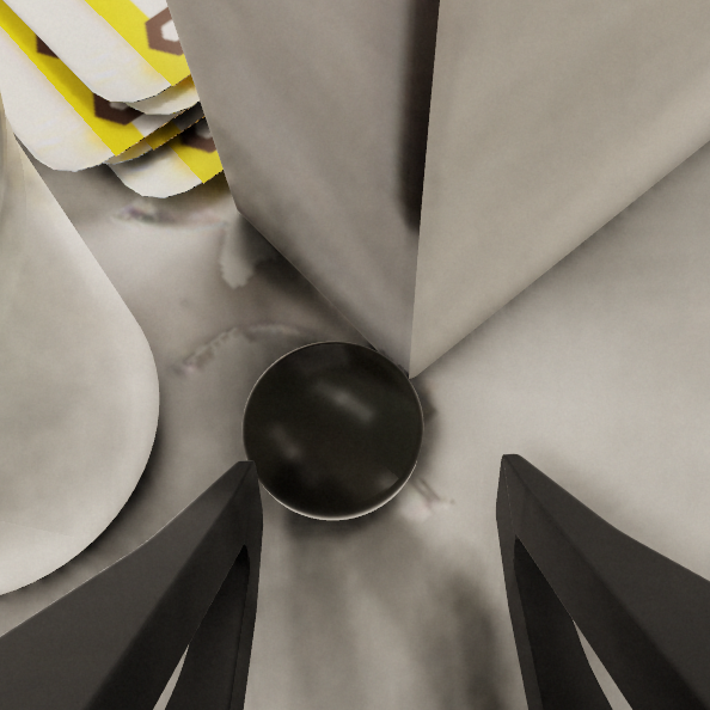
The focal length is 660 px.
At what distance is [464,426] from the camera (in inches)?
5.44

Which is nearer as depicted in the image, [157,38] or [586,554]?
[586,554]

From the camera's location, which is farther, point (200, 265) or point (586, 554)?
point (200, 265)

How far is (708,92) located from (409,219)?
0.08 m

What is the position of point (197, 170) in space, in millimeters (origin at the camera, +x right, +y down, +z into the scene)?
(-35, -41, 155)

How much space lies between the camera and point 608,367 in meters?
0.14

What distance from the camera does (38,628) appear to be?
0.204 ft

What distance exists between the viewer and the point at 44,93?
157 millimetres

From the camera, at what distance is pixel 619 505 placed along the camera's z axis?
0.13m

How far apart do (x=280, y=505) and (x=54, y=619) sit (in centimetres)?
7.1

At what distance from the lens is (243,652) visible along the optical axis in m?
0.10

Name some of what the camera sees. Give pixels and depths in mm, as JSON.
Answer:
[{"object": "black cap", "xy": [349, 418], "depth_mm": 129}]

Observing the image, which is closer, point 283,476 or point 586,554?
point 586,554

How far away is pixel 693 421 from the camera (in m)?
0.14

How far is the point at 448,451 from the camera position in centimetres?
13.6

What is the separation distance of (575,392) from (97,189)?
4.70 inches

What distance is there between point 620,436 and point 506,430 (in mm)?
24

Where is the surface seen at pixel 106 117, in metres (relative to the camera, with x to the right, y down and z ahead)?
(-0.055, -0.052, 0.154)
